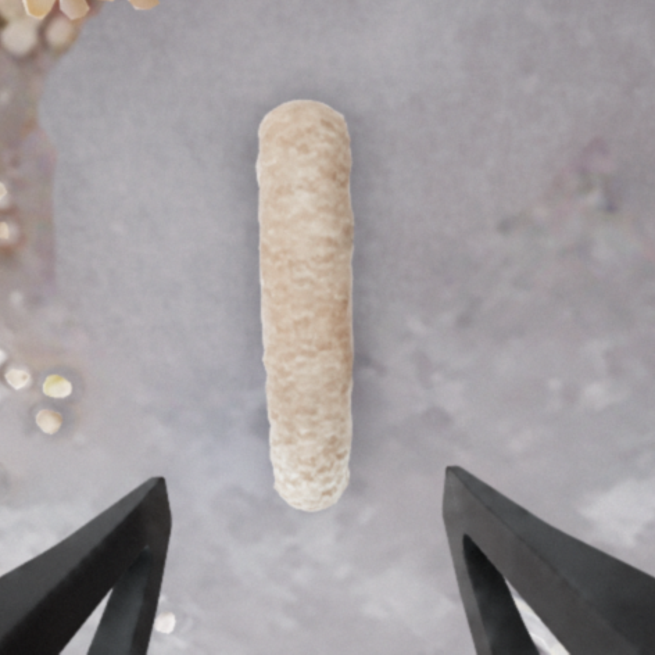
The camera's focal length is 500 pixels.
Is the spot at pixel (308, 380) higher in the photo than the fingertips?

Yes.

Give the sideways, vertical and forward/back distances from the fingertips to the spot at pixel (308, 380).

That's 0.001 meters right, 0.017 meters up and 0.022 meters forward.

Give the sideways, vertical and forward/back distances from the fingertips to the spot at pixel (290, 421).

That's 0.004 meters left, 0.005 meters up and 0.021 meters forward.

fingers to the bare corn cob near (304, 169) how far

Around 0.077 meters, I'd say.

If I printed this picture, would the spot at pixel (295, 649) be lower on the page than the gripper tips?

Yes.

